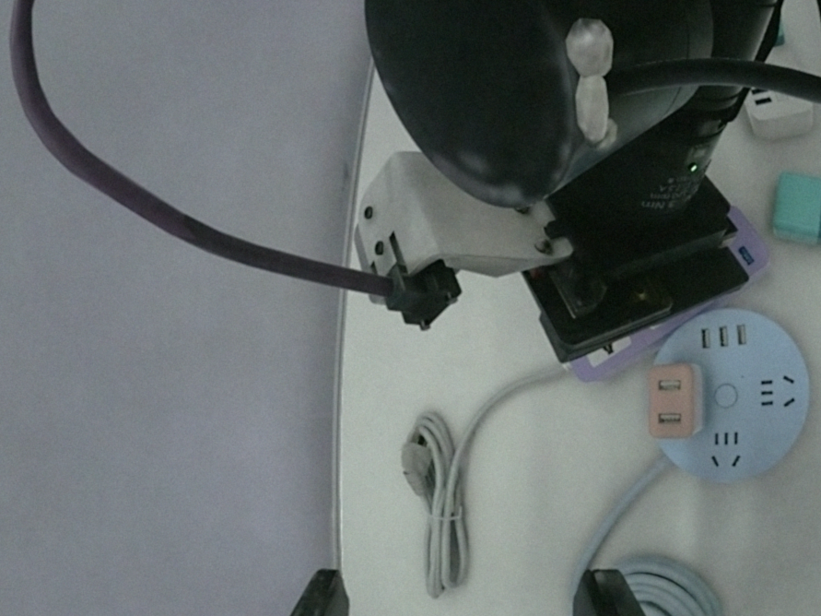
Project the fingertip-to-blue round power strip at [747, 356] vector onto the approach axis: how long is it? 14.4 cm.
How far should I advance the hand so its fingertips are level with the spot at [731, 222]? 10.3 cm.
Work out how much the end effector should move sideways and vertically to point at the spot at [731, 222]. Right 11.5 cm, then up 8.1 cm.
